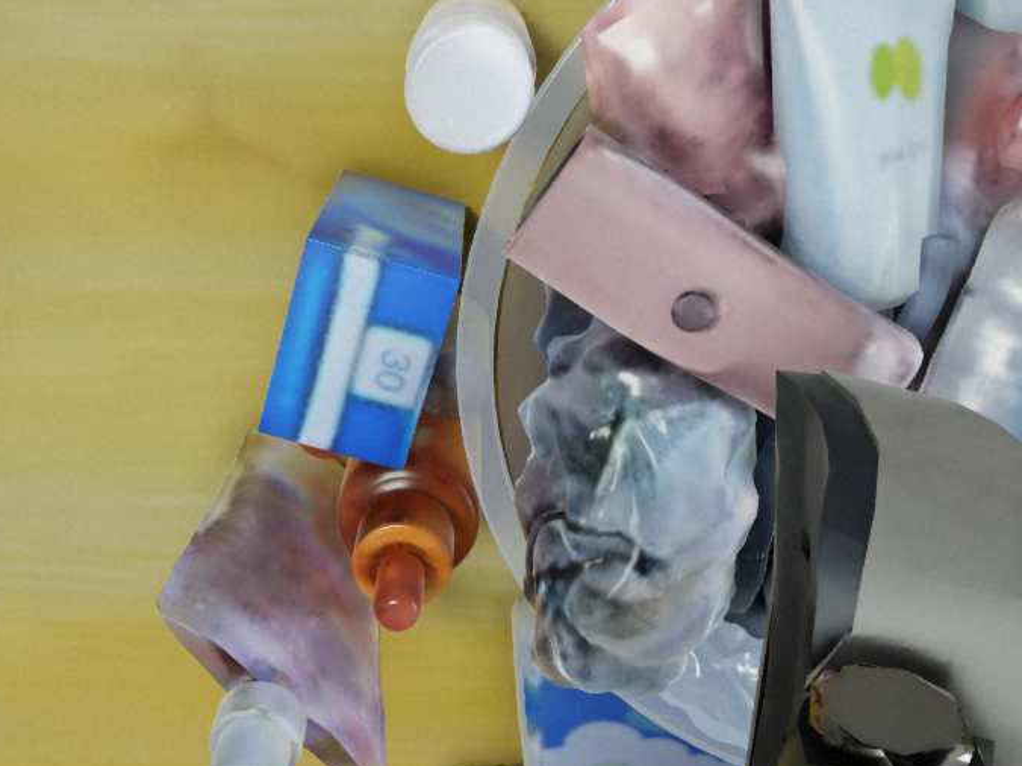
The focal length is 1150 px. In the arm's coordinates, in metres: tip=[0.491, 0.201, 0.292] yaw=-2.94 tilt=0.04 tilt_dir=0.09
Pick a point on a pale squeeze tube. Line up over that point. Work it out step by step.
Pale squeeze tube: at (845, 111)
Where the gripper would land: (407, 137)
Error right in the picture ≈ 0.094 m
Error up in the picture ≈ 0.023 m
Picture right, in the arm's axes = (cos(yaw), sin(yaw)) = (cos(-2.94), sin(-2.94)) = (-0.980, -0.200)
Picture up, in the arm's axes = (-sin(yaw), cos(yaw)) = (0.200, -0.980)
Move = error right * picture right + error up * picture up = 0.094 * (-0.980, -0.200) + 0.023 * (0.200, -0.980) = (-0.088, -0.041) m
Target = tip + move = (0.491, 0.201) + (-0.088, -0.041) = (0.403, 0.160) m
Length of the move = sqrt((-0.088)^2 + (-0.041)^2) = 0.097 m
Lined up already (within 0.02 m)? 0.097 >= 0.02, so no
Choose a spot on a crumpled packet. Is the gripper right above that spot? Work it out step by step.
Crumpled packet: at (629, 500)
Where the gripper would land: (407, 137)
Error right in the picture ≈ 0.053 m
Error up in the picture ≈ -0.059 m
Picture right, in the arm's axes = (cos(yaw), sin(yaw)) = (cos(-2.94), sin(-2.94)) = (-0.980, -0.200)
Picture up, in the arm's axes = (-sin(yaw), cos(yaw)) = (0.200, -0.980)
Move = error right * picture right + error up * picture up = 0.053 * (-0.980, -0.200) + (-0.059) * (0.200, -0.980) = (-0.064, 0.047) m
Target = tip + move = (0.491, 0.201) + (-0.064, 0.047) = (0.427, 0.248) m
Length of the move = sqrt((-0.064)^2 + 0.047^2) = 0.079 m
Lined up (within 0.02 m)? 0.079 >= 0.02, so no
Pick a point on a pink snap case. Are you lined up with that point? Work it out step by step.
Pink snap case: at (721, 323)
Where the gripper would land: (407, 137)
Error right in the picture ≈ 0.071 m
Error up in the picture ≈ -0.020 m
Picture right, in the arm's axes = (cos(yaw), sin(yaw)) = (cos(-2.94), sin(-2.94)) = (-0.980, -0.200)
Picture up, in the arm's axes = (-sin(yaw), cos(yaw)) = (0.200, -0.980)
Move = error right * picture right + error up * picture up = 0.071 * (-0.980, -0.200) + (-0.020) * (0.200, -0.980) = (-0.074, 0.005) m
Target = tip + move = (0.491, 0.201) + (-0.074, 0.005) = (0.417, 0.206) m
Length of the move = sqrt((-0.074)^2 + 0.005^2) = 0.074 m
Lined up (within 0.02 m)? 0.074 >= 0.02, so no
